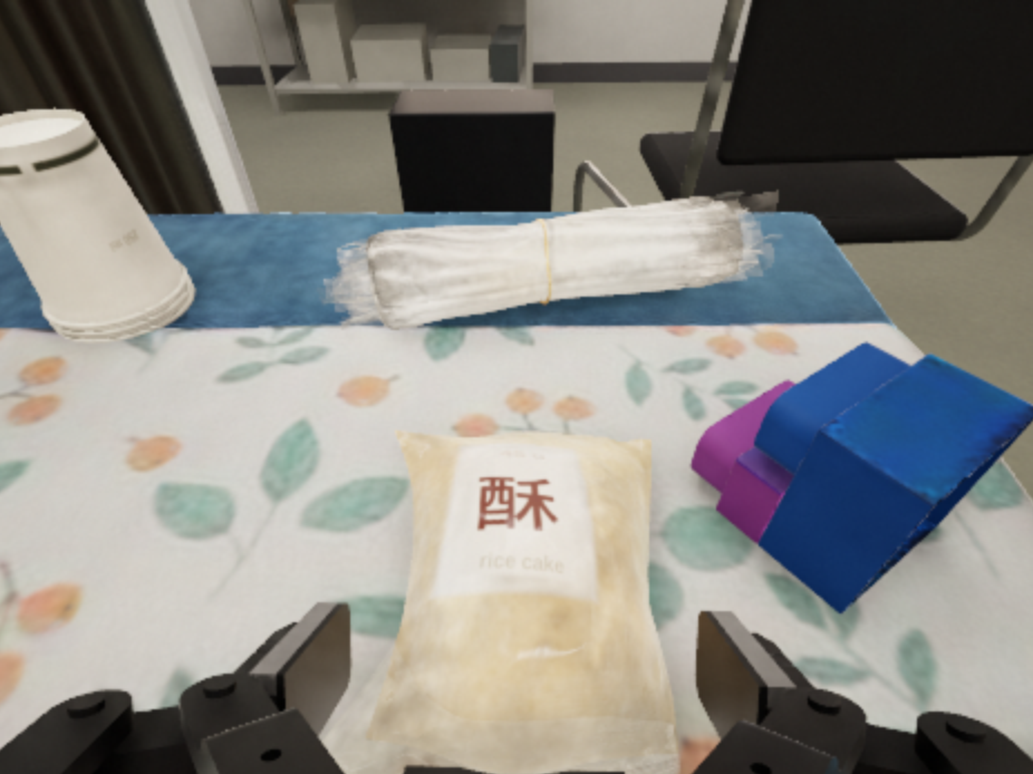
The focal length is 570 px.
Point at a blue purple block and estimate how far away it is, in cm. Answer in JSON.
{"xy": [913, 442], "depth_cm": 16.8}
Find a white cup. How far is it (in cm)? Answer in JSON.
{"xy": [81, 204], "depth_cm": 27.4}
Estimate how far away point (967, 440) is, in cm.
16.8
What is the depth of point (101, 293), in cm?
29.7
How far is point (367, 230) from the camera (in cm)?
40.1
